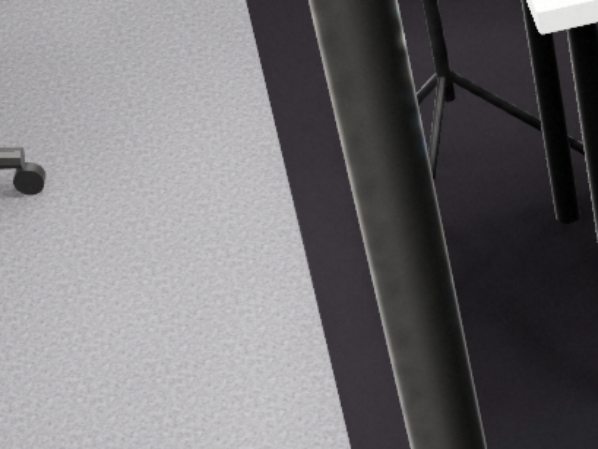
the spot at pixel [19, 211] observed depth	4.00 meters
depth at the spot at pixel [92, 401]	3.55 meters
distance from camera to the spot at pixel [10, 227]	3.96 meters
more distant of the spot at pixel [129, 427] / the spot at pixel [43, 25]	the spot at pixel [43, 25]
